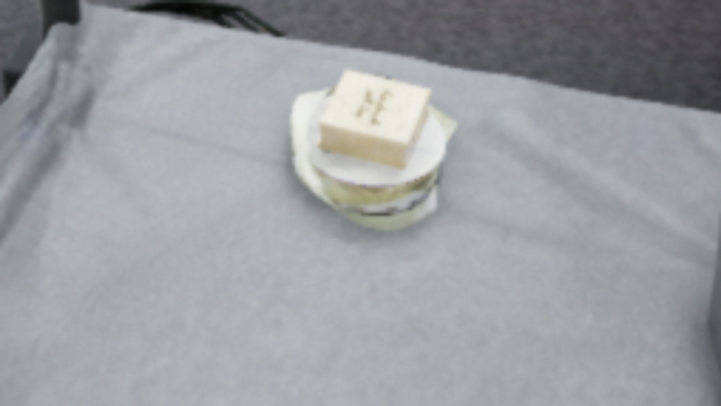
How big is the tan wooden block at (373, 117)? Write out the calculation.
Real span: about 5.6 cm
Edge pixels: (326, 106), (422, 130)
Span in the image = sqrt((422 - 326)^2 + (130 - 106)^2) = 99 px
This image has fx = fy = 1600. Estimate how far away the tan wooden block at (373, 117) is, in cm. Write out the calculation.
Depth = focal length * real span / span in the image = 1600 * 5.6 / 99 = 90.5 cm
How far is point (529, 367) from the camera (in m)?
0.778
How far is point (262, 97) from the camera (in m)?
0.947
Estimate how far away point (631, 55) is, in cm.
221.9
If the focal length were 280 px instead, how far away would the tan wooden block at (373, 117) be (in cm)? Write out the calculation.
Depth = focal length * real span / span in the image = 280 * 5.6 / 99 = 15.8 cm
